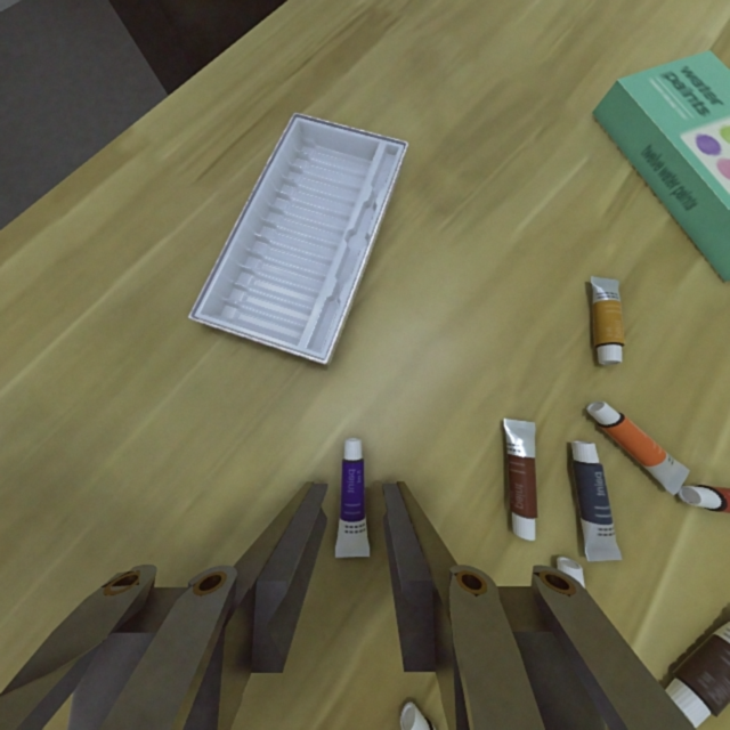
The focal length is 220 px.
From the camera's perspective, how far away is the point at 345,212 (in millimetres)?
168

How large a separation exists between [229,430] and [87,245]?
0.606ft

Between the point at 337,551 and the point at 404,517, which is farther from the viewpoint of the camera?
the point at 337,551

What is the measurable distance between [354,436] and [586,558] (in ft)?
0.505

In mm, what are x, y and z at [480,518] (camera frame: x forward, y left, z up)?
(132, -70, -93)

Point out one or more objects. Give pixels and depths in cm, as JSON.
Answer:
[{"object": "reddish brown watercolor tube", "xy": [526, 456], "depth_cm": 12.8}, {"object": "purple watercolor tube", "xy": [350, 546], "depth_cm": 12.3}, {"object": "white plastic storage tray", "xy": [305, 252], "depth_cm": 16.1}, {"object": "navy blue paint tube", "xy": [603, 550], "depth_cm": 12.4}, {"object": "orange watercolor tube", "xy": [630, 431], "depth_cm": 12.9}]

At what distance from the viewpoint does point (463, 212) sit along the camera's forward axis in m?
0.174

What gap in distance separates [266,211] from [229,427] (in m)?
0.160

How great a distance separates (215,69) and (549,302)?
36.1 cm

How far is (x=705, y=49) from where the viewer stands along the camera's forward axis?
0.211 m

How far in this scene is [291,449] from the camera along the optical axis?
5.46 inches

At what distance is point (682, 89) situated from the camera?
171 mm

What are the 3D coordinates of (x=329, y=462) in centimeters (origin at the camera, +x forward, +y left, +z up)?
(13.7, 2.3, -6.2)

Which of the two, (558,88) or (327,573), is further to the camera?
(558,88)

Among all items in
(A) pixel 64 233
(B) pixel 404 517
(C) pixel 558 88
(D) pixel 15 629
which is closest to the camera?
(B) pixel 404 517

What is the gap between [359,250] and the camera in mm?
154

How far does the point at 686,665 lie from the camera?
0.377ft

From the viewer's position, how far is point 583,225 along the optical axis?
17.2cm
